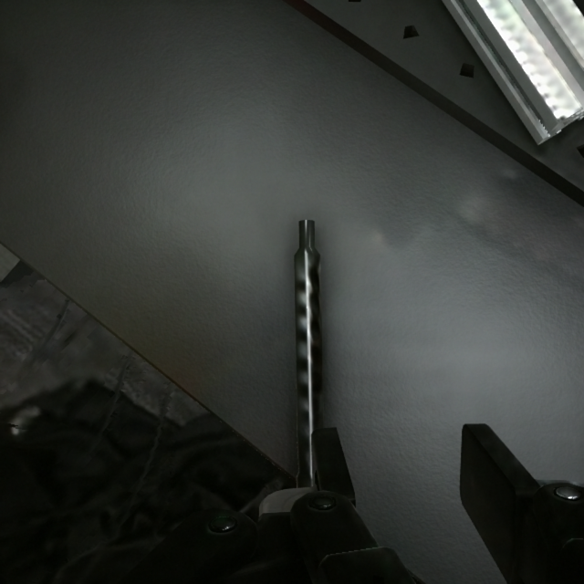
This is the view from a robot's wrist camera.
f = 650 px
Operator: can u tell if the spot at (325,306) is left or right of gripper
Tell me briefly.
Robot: Pretty sure it's left.
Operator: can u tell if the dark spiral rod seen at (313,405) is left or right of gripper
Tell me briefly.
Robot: Pretty sure it's left.
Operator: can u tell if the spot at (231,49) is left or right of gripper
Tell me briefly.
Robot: Pretty sure it's left.
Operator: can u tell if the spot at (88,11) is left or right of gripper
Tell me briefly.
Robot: Pretty sure it's left.
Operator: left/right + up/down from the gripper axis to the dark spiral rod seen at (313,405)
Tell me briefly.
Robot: Go 18 mm to the left and 10 mm down.
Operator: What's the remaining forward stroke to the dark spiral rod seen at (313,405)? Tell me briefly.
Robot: The dark spiral rod seen at (313,405) is 69 mm ahead.
